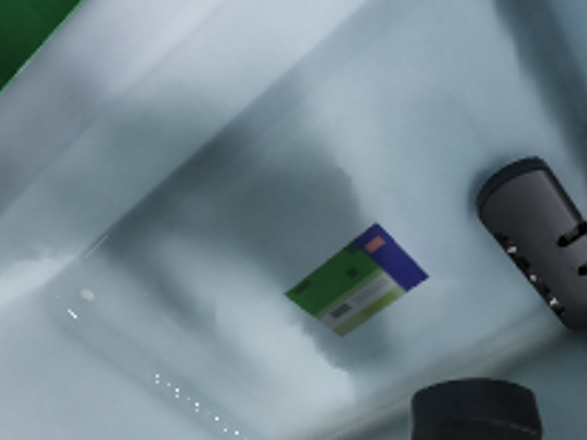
Operator: Based on this photo, what's the distance between the surface at (137, 305) and the surface at (378, 424)?
Robot: 13.6 cm.
Operator: please estimate depth for the surface at (267, 302)
Robot: 21.9 cm.
Operator: Am I right that the surface at (137, 305) is closer to the camera than the surface at (534, 137), or not? True or false?
Robot: False.
